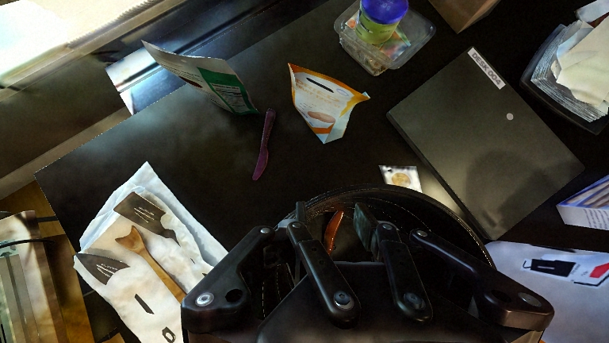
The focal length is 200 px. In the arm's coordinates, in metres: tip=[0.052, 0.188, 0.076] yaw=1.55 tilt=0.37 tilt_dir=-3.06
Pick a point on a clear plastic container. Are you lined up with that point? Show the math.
Clear plastic container: pixel (392, 58)
Going straight down, the gripper lands at: (320, 205)
Offset right in the image ≈ 0.174 m
Offset up in the image ≈ 0.320 m
Image right, in the arm's axes = (cos(yaw), sin(yaw)) = (cos(1.55), sin(1.55)) = (0.021, 1.000)
Image up, in the arm's axes = (-sin(yaw), cos(yaw)) = (-1.000, 0.021)
Move = offset right × image right + offset up × image up = 0.174 × (0.021, 1.000) + 0.320 × (-1.000, 0.021) = (-0.316, 0.181) m
Target = tip + move = (0.052, 0.188) + (-0.316, 0.181) = (-0.264, 0.369) m
Length of the move = √((-0.316)² + 0.181²) = 0.364 m
Lined up (within 0.02 m)? 0.364 ≥ 0.02, so no
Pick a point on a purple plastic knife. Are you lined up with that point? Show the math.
Purple plastic knife: pixel (271, 117)
Going straight down, the gripper lands at: (320, 205)
Offset right in the image ≈ -0.100 m
Offset up in the image ≈ 0.194 m
Image right, in the arm's axes = (cos(yaw), sin(yaw)) = (cos(1.55), sin(1.55)) = (0.021, 1.000)
Image up, in the arm's axes = (-sin(yaw), cos(yaw)) = (-1.000, 0.021)
Move = offset right × image right + offset up × image up = -0.100 × (0.021, 1.000) + 0.194 × (-1.000, 0.021) = (-0.196, -0.096) m
Target = tip + move = (0.052, 0.188) + (-0.196, -0.096) = (-0.144, 0.092) m
Length of the move = √((-0.196)² + (-0.096)²) = 0.218 m
Lined up (within 0.02 m)? 0.218 ≥ 0.02, so no
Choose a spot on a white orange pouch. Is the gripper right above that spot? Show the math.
White orange pouch: pixel (321, 91)
Going straight down, the gripper lands at: (320, 205)
Offset right in the image ≈ 0.007 m
Offset up in the image ≈ 0.192 m
Image right, in the arm's axes = (cos(yaw), sin(yaw)) = (cos(1.55), sin(1.55)) = (0.021, 1.000)
Image up, in the arm's axes = (-sin(yaw), cos(yaw)) = (-1.000, 0.021)
Move = offset right × image right + offset up × image up = 0.007 × (0.021, 1.000) + 0.192 × (-1.000, 0.021) = (-0.192, 0.011) m
Target = tip + move = (0.052, 0.188) + (-0.192, 0.011) = (-0.140, 0.199) m
Length of the move = √((-0.192)² + 0.011²) = 0.192 m
Lined up (within 0.02 m)? 0.192 ≥ 0.02, so no
